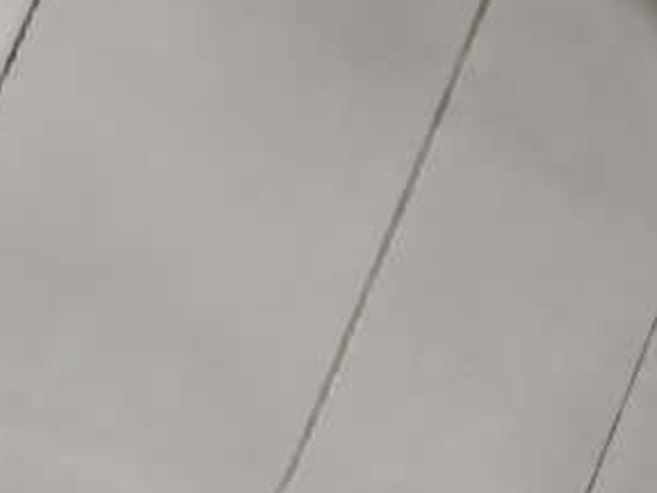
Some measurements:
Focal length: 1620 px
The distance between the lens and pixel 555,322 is 28.6 centimeters.
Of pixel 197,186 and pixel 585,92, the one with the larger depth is pixel 585,92.
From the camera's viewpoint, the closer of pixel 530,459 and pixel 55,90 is pixel 55,90.
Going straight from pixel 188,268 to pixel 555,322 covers 8.5 centimeters.
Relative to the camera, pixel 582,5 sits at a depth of 27.3 centimeters.
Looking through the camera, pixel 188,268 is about 22.5 centimeters away.
